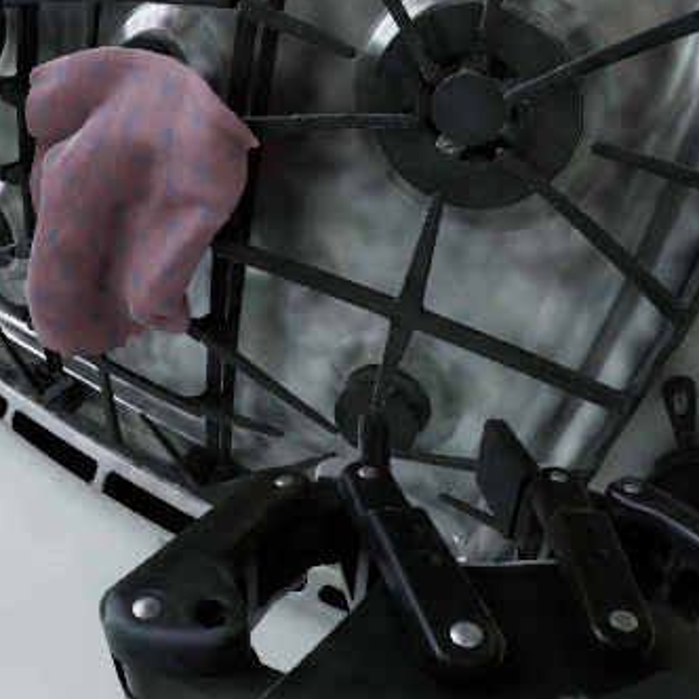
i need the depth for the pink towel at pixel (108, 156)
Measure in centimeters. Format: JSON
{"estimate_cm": 29.4}

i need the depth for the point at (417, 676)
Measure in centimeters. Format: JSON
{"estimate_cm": 6.6}

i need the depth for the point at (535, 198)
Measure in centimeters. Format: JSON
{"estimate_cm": 30.0}

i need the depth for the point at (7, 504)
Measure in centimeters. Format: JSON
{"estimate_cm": 50.2}

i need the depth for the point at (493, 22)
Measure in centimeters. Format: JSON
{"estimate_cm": 20.8}

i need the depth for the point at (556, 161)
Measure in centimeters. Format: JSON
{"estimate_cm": 25.9}

